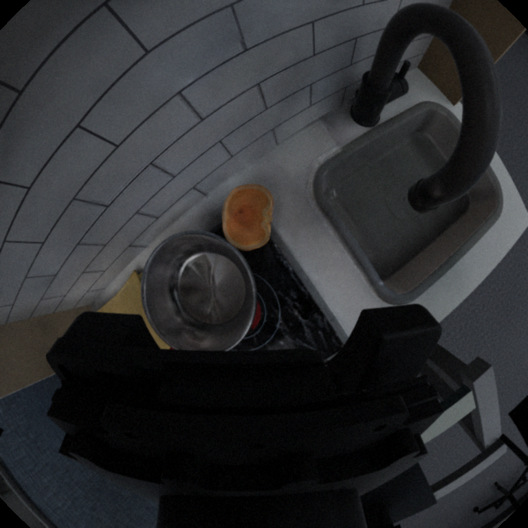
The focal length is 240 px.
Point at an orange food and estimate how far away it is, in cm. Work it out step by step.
Pixel: (252, 222)
Endpoints: (248, 184), (248, 250)
Apparent size = 250 − 184 = 66 px
Physical size ≈ 6.2 cm
Depth = focal length × physical size / apparent size = 240 × 6.2 / 66 = 22.5 cm
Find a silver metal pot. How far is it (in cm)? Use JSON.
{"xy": [192, 304], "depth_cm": 26.6}
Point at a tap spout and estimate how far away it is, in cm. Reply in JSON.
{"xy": [427, 194], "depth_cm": 13.3}
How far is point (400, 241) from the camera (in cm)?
28.9
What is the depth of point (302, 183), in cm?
24.8
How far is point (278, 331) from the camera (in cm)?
25.3
